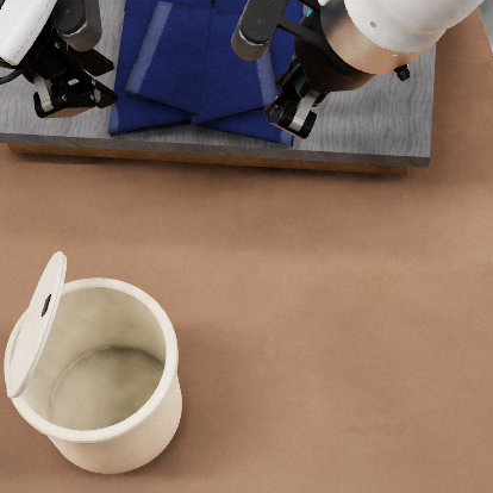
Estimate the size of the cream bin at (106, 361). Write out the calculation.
Real size ≈ 16.7 cm
Opposite edges: (13, 329), (180, 413)
Apparent size = √((180 − 13)² + (413 − 329)²) = 187 px
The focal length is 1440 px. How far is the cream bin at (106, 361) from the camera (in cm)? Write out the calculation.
Depth = focal length × real size ÷ apparent size = 1440 × 16.7 ÷ 187 = 128.6 cm
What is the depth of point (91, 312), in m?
1.257
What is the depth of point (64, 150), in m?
1.419
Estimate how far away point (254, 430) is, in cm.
129.1
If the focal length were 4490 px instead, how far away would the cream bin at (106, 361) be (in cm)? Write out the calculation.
Depth = focal length × real size ÷ apparent size = 4490 × 16.7 ÷ 187 = 401.0 cm
